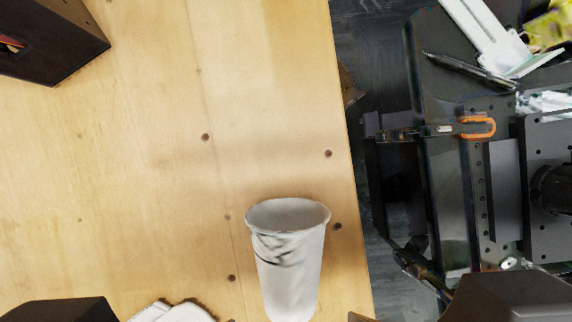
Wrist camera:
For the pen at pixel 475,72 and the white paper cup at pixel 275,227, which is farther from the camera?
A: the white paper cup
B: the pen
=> B
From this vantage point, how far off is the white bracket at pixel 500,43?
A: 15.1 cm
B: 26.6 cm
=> B
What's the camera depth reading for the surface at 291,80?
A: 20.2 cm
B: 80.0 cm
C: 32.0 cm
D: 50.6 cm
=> A
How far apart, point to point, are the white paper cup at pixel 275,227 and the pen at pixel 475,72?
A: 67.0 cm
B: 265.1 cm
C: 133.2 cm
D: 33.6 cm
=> D
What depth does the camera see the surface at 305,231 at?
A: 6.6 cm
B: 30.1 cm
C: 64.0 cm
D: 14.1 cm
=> D
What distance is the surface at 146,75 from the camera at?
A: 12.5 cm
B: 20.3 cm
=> B
